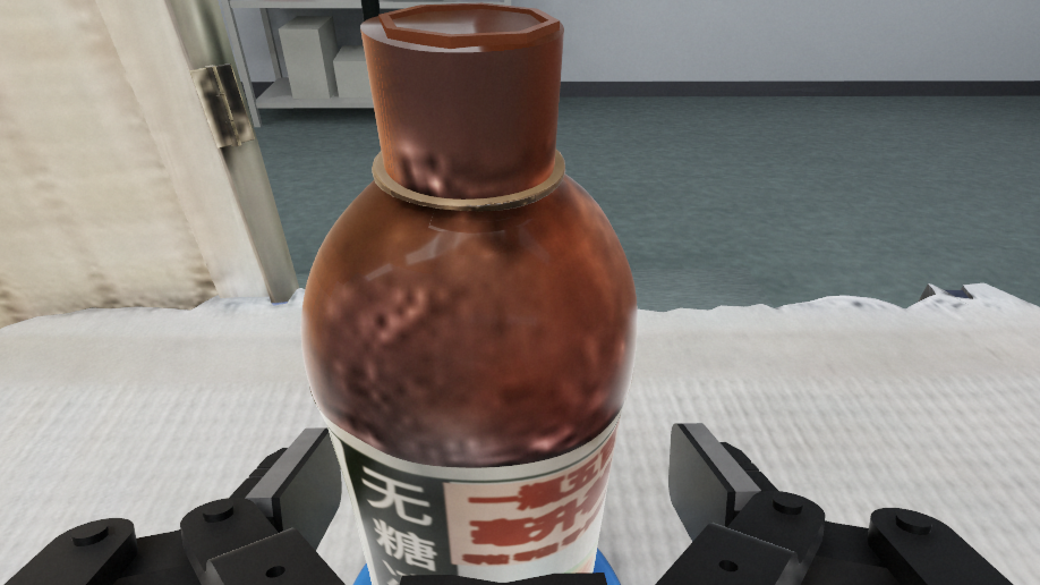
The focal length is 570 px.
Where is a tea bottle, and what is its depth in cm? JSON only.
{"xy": [509, 328], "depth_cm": 8.4}
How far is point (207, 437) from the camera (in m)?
0.28
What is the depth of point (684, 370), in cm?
32.6
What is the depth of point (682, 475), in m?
0.14
